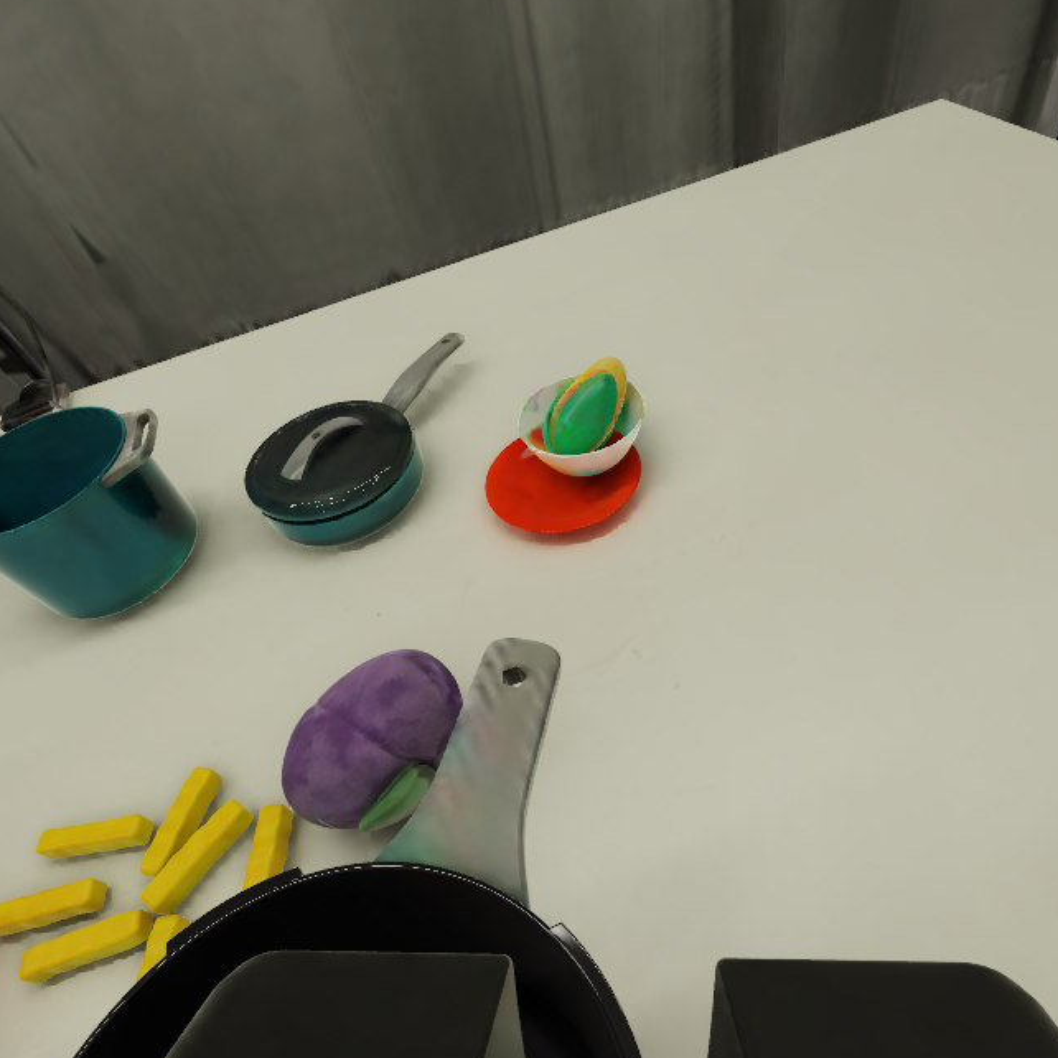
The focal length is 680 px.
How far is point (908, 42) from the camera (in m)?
0.924
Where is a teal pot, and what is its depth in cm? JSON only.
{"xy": [42, 503], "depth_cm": 45.2}
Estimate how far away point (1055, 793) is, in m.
0.273
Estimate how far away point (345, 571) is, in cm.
41.8
